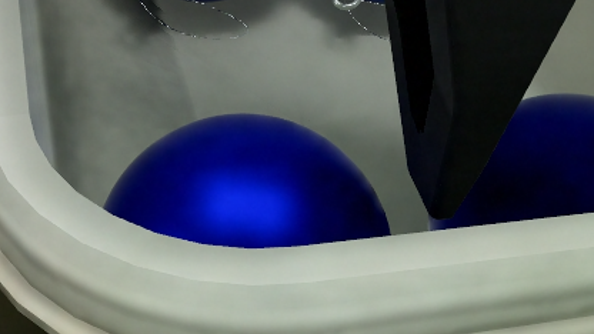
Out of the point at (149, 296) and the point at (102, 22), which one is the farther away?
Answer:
The point at (102, 22)
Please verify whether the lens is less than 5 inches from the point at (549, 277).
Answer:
Yes
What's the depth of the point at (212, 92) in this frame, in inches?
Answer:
9.0 inches
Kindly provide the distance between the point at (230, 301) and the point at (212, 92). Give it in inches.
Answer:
5.7 inches
